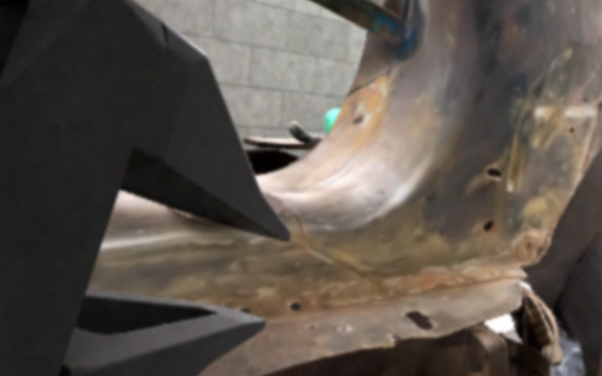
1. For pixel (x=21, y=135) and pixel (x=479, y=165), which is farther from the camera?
pixel (x=479, y=165)
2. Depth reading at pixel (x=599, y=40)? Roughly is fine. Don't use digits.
forty-four centimetres
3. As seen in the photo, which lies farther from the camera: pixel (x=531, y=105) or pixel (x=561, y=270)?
pixel (x=561, y=270)
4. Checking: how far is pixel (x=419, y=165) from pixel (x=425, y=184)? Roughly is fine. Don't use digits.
two centimetres
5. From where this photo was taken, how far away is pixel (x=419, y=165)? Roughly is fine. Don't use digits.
forty-four centimetres
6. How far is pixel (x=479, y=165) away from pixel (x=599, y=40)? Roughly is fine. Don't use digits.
eighteen centimetres
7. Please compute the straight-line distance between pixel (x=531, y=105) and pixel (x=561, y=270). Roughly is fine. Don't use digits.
fifty-one centimetres
